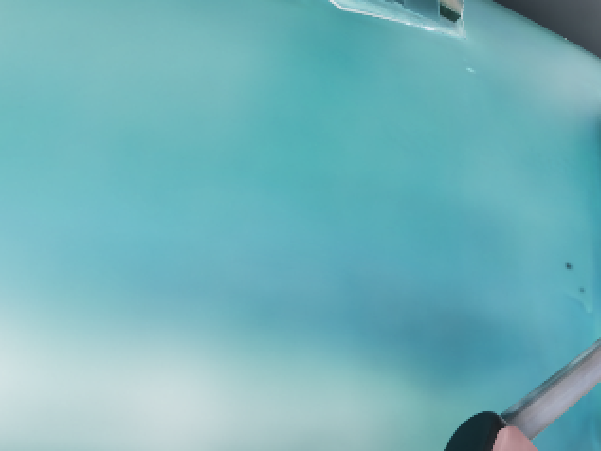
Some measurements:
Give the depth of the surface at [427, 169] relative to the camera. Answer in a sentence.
The surface at [427, 169] lies at roughly 28.8 cm from the camera.

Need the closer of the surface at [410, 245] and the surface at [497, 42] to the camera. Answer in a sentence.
The surface at [410, 245] and the surface at [497, 42] differ in depth, and the closer of them is the surface at [410, 245].

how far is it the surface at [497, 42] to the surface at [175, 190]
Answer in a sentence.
distance from the surface at [497, 42] to the surface at [175, 190] is roughly 26.1 cm

